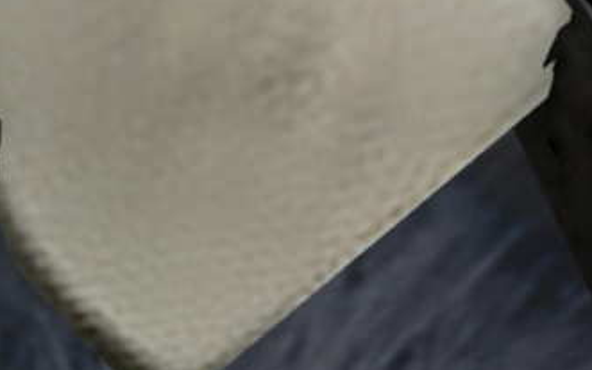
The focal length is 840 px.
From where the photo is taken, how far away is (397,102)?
0.209 ft

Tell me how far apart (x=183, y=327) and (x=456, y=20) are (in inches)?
1.50

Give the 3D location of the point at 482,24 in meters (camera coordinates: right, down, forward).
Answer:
(0.013, -0.011, 0.060)

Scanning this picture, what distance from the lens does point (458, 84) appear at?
0.06m

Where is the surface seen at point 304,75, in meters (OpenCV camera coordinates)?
(0.001, -0.008, 0.062)

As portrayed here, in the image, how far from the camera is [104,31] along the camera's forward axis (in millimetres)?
59

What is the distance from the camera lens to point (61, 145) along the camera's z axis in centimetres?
6.5

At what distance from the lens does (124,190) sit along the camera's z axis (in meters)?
0.07

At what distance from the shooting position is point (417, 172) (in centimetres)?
6.8

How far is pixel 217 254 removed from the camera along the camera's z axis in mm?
73

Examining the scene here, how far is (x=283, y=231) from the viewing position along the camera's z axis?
72 mm
